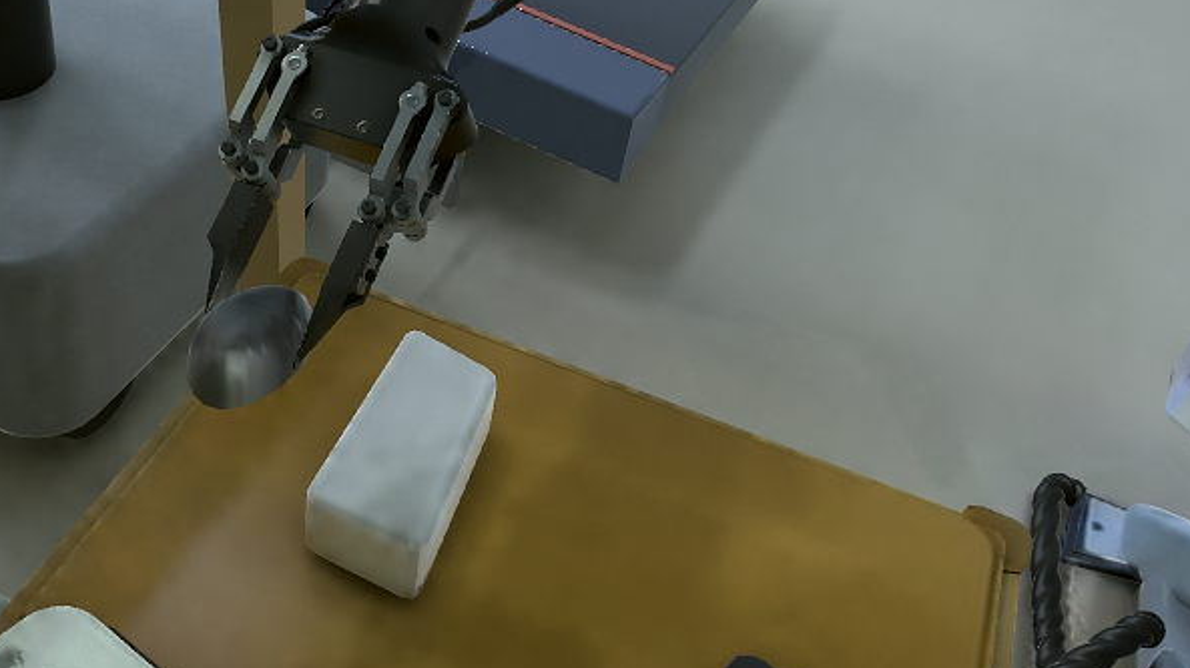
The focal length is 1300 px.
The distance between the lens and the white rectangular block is 660 mm.
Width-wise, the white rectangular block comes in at 69 mm.
